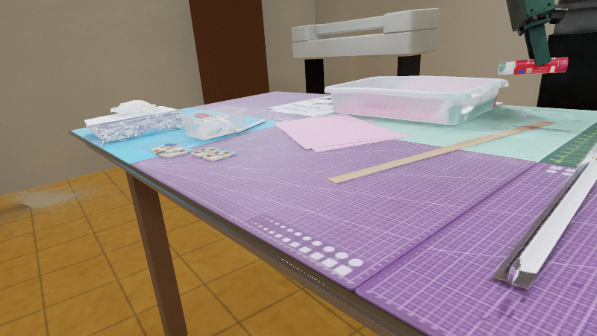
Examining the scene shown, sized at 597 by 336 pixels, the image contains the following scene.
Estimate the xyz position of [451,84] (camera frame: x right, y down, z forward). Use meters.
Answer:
(0.425, -0.231, 1.073)

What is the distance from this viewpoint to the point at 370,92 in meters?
0.969

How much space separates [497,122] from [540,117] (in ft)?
0.348

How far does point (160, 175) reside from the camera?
67.0 centimetres

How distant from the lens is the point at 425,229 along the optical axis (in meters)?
0.427

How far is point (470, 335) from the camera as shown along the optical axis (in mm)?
276

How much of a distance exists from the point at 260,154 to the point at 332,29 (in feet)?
5.525

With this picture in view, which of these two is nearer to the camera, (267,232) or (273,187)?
(267,232)

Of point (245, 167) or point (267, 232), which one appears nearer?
point (267, 232)

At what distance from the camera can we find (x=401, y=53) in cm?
181.3

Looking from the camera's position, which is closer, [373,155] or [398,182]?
[398,182]

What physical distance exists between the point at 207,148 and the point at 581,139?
72.1 cm

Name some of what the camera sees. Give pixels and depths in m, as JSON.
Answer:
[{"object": "purple cutting mat", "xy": [348, 235], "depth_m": 0.422}, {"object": "long metal ruler", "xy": [523, 268], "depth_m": 0.345}, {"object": "white equipment", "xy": [310, 44], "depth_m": 2.292}]

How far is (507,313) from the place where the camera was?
297 mm

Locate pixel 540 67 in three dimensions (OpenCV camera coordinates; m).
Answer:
(0.486, -0.201, 0.794)

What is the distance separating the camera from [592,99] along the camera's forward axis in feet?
3.372

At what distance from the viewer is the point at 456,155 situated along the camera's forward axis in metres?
0.668

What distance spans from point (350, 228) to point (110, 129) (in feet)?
2.668
